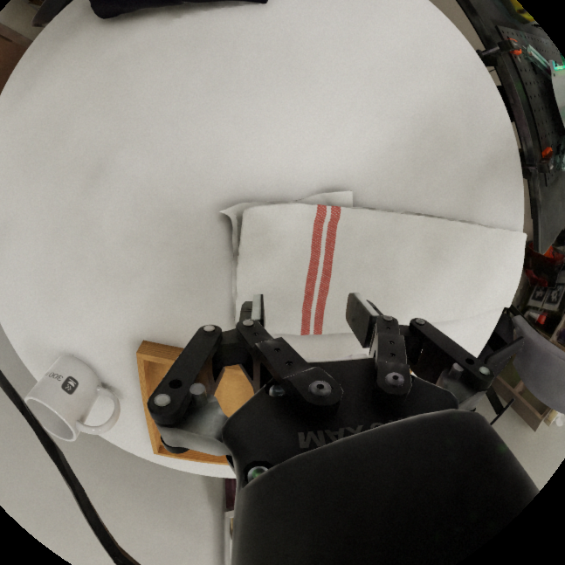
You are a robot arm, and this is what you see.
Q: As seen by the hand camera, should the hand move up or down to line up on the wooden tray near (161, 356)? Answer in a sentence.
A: To be aimed dead at the wooden tray near (161, 356), I should move in my camera view down.
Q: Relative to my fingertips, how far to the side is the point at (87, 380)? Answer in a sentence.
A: Laterally, the point at (87, 380) lies away from the gripper tips by 260 mm left.
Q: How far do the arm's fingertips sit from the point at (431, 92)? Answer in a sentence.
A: The separation between the fingertips and the point at (431, 92) measures 287 mm.
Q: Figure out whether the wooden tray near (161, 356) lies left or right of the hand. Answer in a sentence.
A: Relative to the gripper, the wooden tray near (161, 356) is on the left.
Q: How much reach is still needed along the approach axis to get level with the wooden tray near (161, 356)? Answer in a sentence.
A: Along the gripper's pointing direction, the wooden tray near (161, 356) lies ahead of the fingertips by 48 mm.
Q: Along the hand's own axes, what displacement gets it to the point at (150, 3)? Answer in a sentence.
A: The fingertips will meet the point at (150, 3) after a gripper-frame move of 142 mm left, 285 mm up and 48 mm forward.
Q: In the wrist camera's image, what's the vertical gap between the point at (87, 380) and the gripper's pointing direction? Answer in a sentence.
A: Seen from the wrist camera, the point at (87, 380) sits off the gripper axis vertically, at 145 mm down.
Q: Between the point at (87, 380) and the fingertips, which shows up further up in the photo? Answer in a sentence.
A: In the photo, the fingertips appear further up.
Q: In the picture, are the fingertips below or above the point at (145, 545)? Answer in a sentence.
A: In the picture, the fingertips are above the point at (145, 545).
